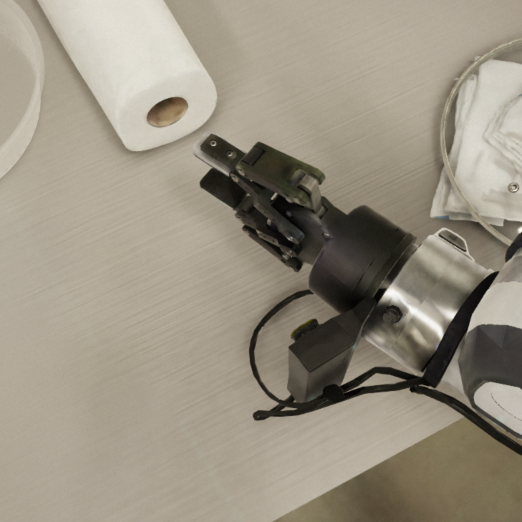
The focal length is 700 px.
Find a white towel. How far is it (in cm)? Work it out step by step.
Pixel: (449, 207)
Edges: (430, 212), (458, 195)
Size in pixels = √((458 - 430)² + (212 - 195)²) = 33 px
True size ≈ 2.9 cm
Depth = focal length · true size / size in pixels = 700 · 2.9 / 33 = 61.5 cm
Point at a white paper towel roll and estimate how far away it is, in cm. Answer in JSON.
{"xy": [169, 81], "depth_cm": 61.0}
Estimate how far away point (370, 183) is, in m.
0.672
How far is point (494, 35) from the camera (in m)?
0.732
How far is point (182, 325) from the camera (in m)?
0.625
